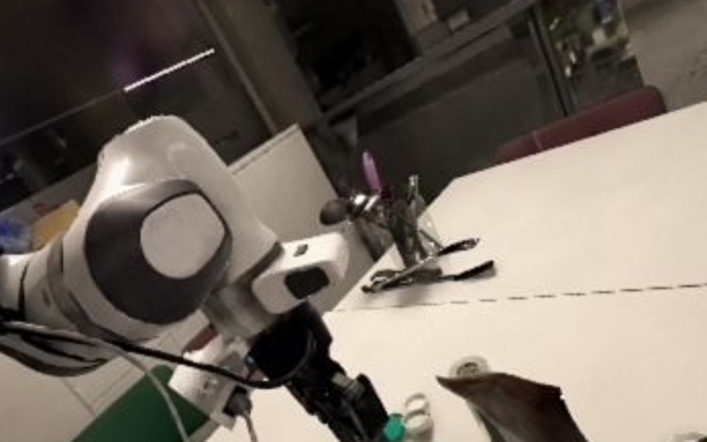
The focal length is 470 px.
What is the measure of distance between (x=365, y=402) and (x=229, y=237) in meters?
0.172

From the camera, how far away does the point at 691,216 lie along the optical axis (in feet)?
2.964

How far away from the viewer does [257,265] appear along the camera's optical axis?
0.350 metres

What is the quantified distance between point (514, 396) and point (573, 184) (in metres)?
0.934

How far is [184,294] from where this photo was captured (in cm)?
26.8

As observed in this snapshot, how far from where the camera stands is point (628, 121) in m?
1.566

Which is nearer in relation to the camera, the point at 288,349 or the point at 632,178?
the point at 288,349

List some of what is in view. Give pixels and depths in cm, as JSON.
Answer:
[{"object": "brown pouch", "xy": [524, 408], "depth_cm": 40.9}]

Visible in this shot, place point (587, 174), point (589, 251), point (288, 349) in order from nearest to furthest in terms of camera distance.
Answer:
point (288, 349) → point (589, 251) → point (587, 174)

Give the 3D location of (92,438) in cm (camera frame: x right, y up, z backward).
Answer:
(-79.6, -65.2, -121.3)

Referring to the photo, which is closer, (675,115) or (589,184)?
(589,184)

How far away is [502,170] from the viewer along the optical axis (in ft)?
5.255

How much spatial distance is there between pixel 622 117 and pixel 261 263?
1491 mm

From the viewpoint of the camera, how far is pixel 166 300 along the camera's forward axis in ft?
0.850

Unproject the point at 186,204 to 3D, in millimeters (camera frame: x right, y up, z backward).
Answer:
(-111, 10, -293)

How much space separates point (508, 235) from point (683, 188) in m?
0.309

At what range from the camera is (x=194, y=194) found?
30.4cm

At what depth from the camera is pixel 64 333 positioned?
261 mm
